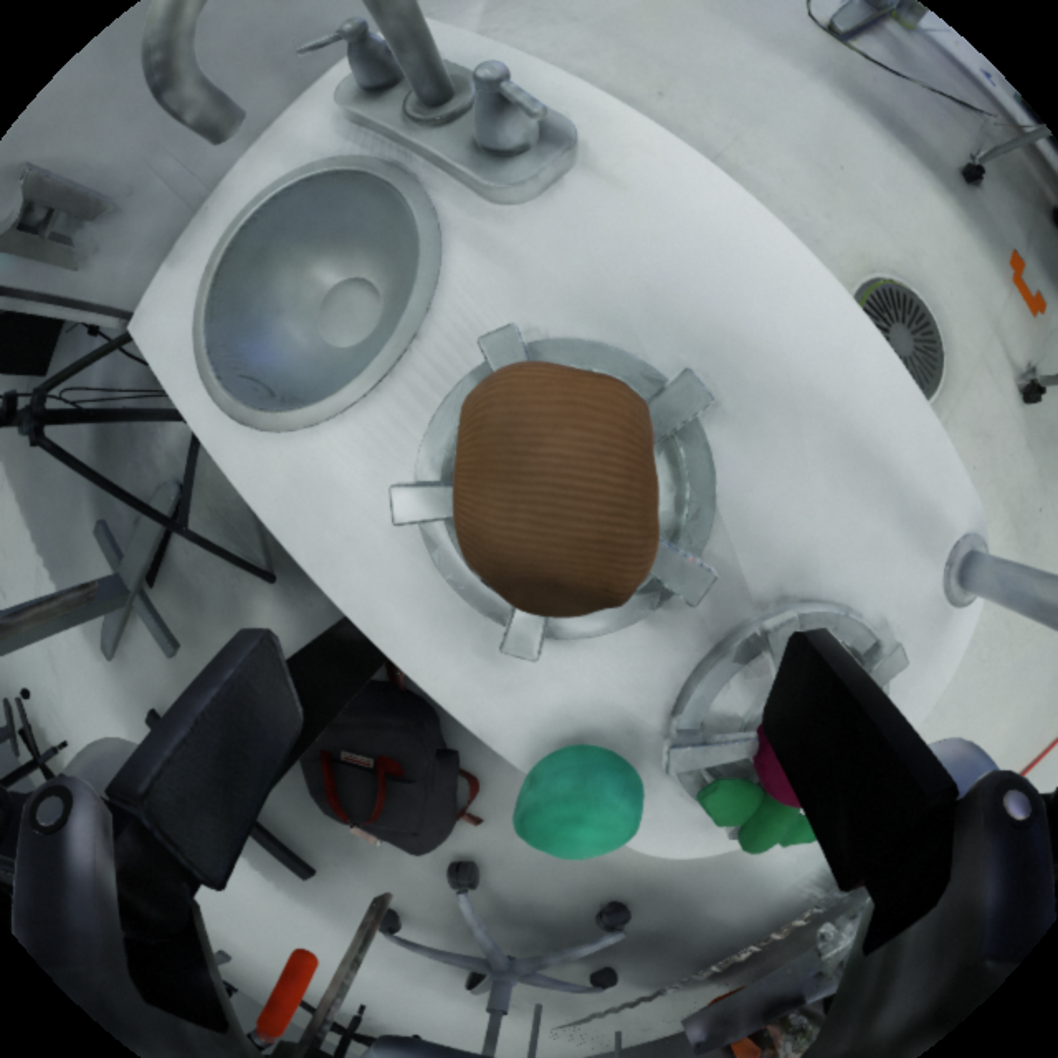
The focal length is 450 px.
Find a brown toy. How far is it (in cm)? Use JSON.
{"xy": [538, 455], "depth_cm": 10.5}
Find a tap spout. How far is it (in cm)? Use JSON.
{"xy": [230, 116], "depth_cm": 9.1}
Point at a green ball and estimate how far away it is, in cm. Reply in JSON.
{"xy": [592, 792], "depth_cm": 16.6}
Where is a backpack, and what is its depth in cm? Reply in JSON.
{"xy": [374, 782], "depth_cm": 68.1}
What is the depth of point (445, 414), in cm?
18.6
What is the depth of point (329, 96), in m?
0.17
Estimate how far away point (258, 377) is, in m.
0.23
